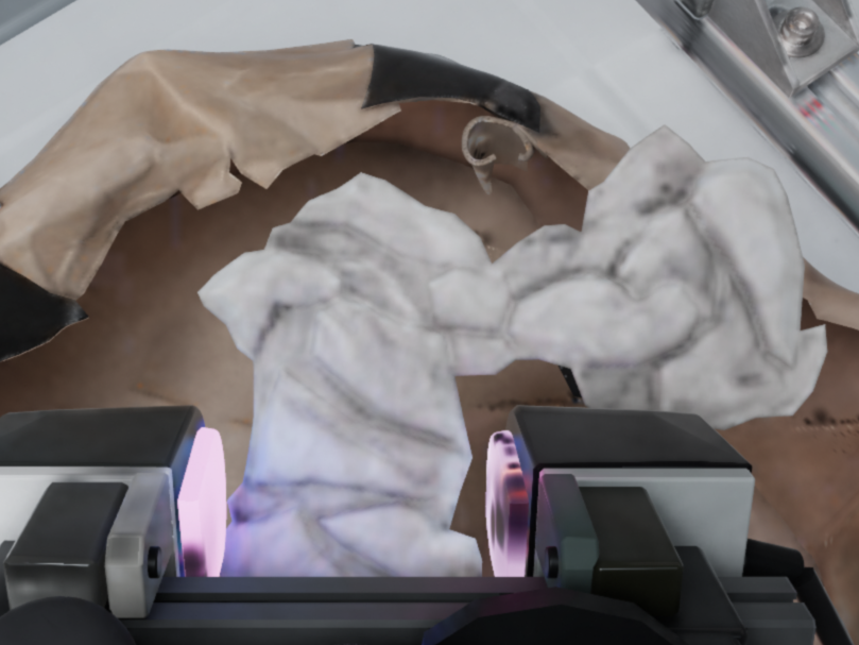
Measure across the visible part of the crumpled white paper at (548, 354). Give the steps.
Real size ~ 8.0 cm
Edges: (253, 401), (801, 314)
Size in pixels = sqrt((801 - 253)**2 + (401 - 314)**2) = 555 px
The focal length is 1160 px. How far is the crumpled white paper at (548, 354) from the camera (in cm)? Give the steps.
Distance from the camera = focal length * real size / size in pixels = 1160 * 8.0 / 555 = 16.7 cm
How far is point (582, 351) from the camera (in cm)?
16.8
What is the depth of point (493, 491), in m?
0.15
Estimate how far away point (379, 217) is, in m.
0.17
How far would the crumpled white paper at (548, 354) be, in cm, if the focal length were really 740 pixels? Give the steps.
Distance from the camera = focal length * real size / size in pixels = 740 * 8.0 / 555 = 10.7 cm
